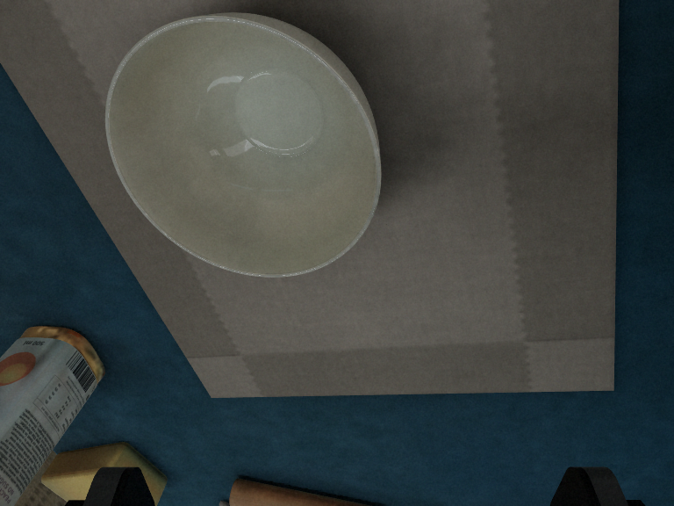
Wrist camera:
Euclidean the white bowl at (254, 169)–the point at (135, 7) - 0.093 m
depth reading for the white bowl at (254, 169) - 0.278 m
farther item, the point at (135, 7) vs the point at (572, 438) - The point at (572, 438)
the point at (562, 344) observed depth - 0.322 m
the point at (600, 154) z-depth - 0.247 m
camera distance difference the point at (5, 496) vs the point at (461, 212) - 0.066 m
